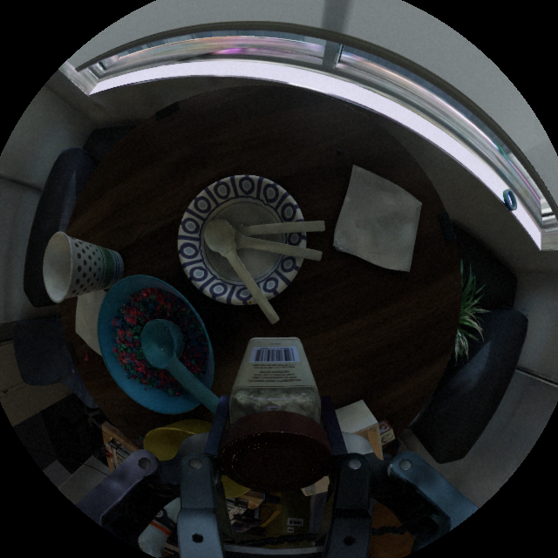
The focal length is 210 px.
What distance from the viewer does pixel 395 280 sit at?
10.23 inches

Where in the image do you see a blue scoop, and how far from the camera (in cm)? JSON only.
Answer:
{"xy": [163, 352], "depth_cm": 23.5}

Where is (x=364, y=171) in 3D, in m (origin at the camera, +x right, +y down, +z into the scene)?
(0.115, -0.146, 0.243)

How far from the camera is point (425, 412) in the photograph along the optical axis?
0.89 metres

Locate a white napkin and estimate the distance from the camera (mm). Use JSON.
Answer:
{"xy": [389, 230], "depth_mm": 247}

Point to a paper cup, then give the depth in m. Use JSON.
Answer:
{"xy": [63, 256], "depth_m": 0.184}

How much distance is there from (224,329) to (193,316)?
47 millimetres

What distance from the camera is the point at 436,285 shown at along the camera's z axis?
10.20 inches

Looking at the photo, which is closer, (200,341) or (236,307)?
(200,341)

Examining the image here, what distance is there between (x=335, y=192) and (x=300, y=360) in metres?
0.23

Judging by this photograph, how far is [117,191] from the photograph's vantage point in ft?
0.86

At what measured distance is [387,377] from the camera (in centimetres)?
26.2

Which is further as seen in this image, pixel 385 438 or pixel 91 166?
pixel 91 166

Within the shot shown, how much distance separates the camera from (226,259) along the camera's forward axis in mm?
261

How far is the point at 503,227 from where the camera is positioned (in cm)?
56.3

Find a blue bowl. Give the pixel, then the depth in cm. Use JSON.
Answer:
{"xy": [109, 301], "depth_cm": 20.6}

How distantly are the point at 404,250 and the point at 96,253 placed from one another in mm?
415

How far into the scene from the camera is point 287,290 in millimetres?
262

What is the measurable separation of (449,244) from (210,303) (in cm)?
37.5

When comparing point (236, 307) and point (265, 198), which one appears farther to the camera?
point (236, 307)

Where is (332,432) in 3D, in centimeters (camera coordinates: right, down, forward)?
(2.2, 6.3, 6.9)
